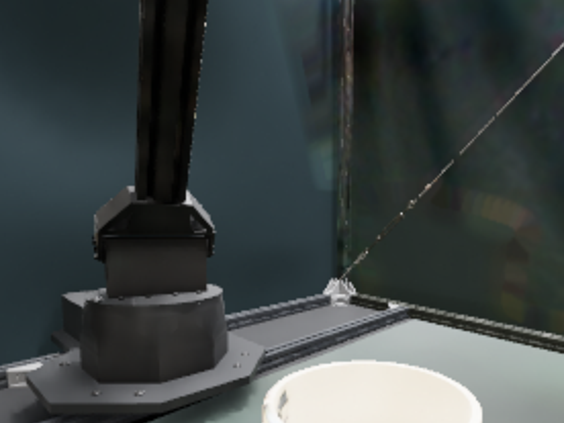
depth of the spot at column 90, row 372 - 425 millimetres.
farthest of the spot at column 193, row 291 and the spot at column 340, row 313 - The spot at column 340, row 313.
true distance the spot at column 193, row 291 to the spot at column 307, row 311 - 339 millimetres.
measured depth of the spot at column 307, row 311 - 751 millimetres.
